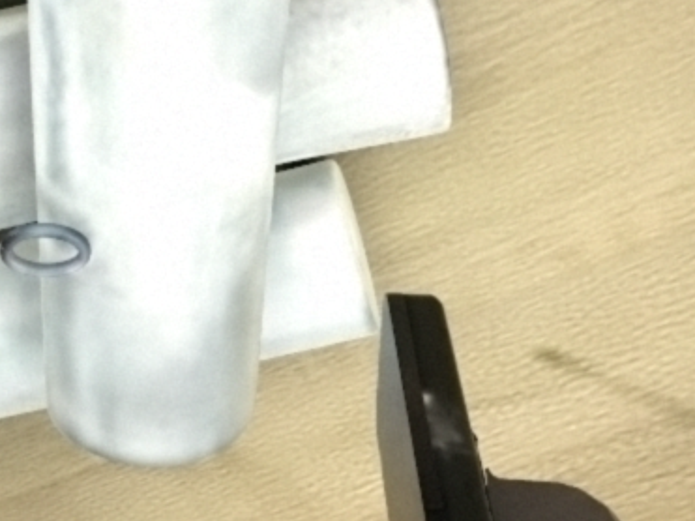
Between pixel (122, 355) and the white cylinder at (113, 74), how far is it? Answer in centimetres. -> Approx. 4.1 cm.
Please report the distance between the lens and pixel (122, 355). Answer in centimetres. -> Approx. 17.4 cm.
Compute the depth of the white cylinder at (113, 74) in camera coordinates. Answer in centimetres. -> Approx. 15.2 cm.
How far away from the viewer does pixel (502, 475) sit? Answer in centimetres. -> Approx. 28.0 cm.
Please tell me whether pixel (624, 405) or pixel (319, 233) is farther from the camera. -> Pixel (624, 405).
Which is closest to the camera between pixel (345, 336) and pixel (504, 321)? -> Pixel (345, 336).
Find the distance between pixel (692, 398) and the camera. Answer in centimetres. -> Approx. 27.1 cm.
